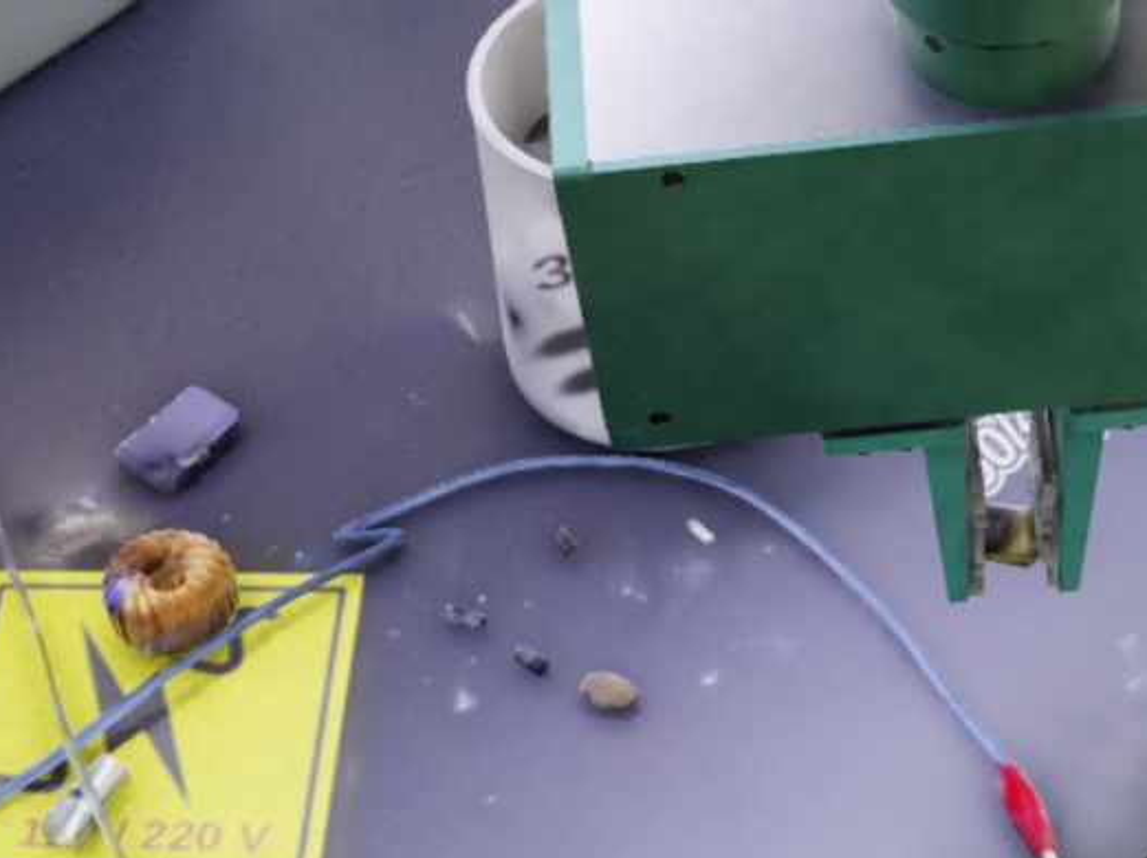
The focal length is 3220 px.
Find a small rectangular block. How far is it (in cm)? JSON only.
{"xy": [199, 441], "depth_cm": 81.0}
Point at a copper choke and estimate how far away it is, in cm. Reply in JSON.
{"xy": [175, 584], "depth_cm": 77.6}
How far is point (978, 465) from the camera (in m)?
0.632
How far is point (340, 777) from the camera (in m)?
0.742
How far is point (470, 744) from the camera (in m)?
0.746
